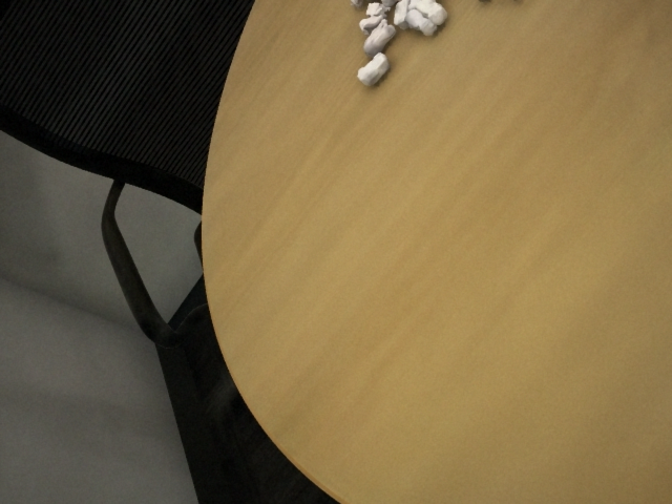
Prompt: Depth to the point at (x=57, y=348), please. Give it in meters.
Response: 1.810 m

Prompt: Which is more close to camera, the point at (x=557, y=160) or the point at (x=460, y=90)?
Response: The point at (x=557, y=160)

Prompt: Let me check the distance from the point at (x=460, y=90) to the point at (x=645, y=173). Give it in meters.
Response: 0.168 m

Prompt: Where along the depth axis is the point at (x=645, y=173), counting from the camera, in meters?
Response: 0.365 m

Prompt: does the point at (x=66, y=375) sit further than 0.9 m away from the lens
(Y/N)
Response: Y

